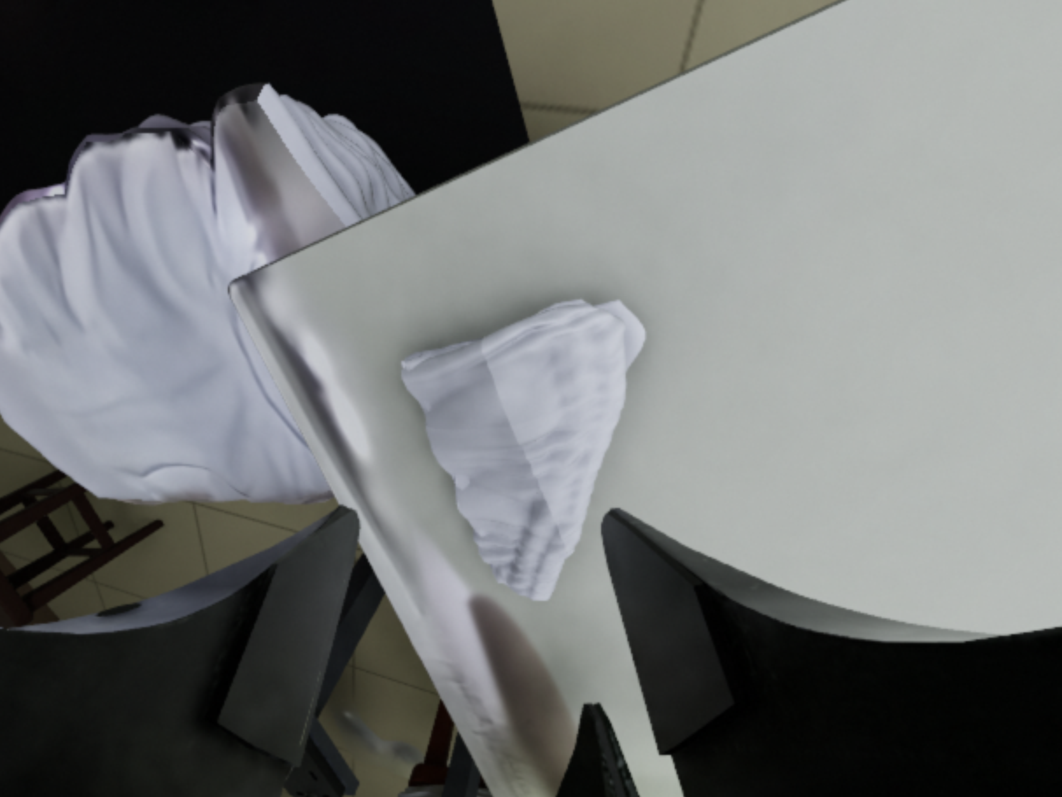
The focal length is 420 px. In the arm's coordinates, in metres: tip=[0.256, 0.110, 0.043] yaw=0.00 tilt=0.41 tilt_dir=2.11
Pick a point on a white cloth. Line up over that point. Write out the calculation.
White cloth: pixel (493, 430)
Going straight down, the gripper lands at: (504, 432)
Offset right in the picture ~ -0.005 m
Offset up in the picture ~ -0.001 m
Picture right, in the arm's axes = (cos(yaw), sin(yaw)) = (cos(0.00), sin(0.00)) = (1.000, 0.000)
Picture up, in the arm's axes = (-sin(yaw), cos(yaw)) = (0.000, 1.000)
Move = offset right * picture right + offset up * picture up = -0.005 * (1.000, 0.000) + (-0.001) * (0.000, 1.000) = (-0.005, -0.001) m
Target = tip + move = (0.256, 0.110) + (-0.005, -0.001) = (0.251, 0.109) m
Distance to move = sqrt((-0.005)**2 + (-0.001)**2) = 0.005 m
Lined up already (within 0.02 m)? 0.005 < 0.02, so yes
